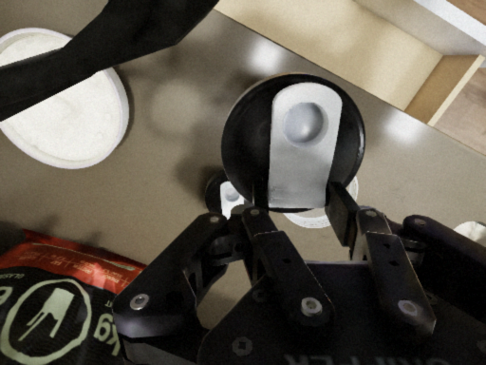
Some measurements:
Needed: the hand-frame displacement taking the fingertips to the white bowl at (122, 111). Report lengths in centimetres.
Estimate: 18.4 cm to the left, 1.9 cm up and 18.5 cm forward.
